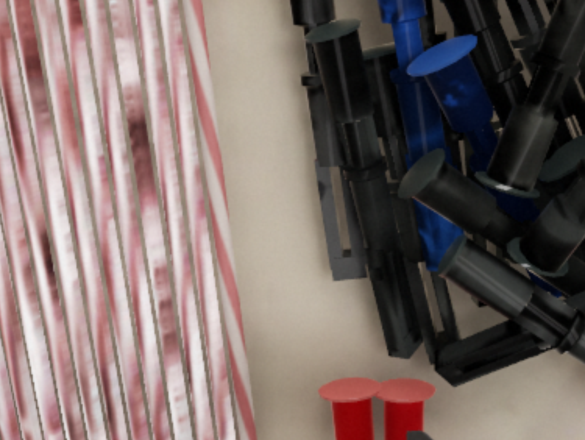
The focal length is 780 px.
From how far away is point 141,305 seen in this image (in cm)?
14.0

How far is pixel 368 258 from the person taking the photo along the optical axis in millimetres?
128

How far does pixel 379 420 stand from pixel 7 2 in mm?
96

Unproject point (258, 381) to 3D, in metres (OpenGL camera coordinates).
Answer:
(-0.006, -0.029, -0.146)

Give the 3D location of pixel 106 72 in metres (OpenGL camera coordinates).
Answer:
(-0.029, 0.024, -0.129)

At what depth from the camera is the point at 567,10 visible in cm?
10.2

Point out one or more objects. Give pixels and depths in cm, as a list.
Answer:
- red striped ink refill (124, 52): 12.7 cm

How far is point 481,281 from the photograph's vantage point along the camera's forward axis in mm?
113

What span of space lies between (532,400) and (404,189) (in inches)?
2.09

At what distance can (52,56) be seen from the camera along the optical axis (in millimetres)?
129

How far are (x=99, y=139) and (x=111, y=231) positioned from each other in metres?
0.016

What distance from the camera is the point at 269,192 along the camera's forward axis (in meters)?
0.136

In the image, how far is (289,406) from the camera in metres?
0.147

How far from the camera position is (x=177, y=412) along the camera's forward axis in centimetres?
14.6

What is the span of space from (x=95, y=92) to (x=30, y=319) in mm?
41
